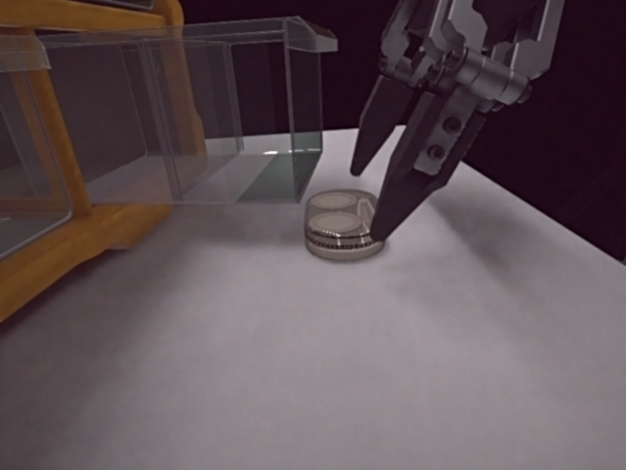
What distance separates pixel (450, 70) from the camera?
4.6 inches
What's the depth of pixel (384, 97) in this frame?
8.7 inches
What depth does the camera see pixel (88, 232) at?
7.0 inches
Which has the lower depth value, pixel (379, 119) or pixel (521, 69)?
pixel (521, 69)
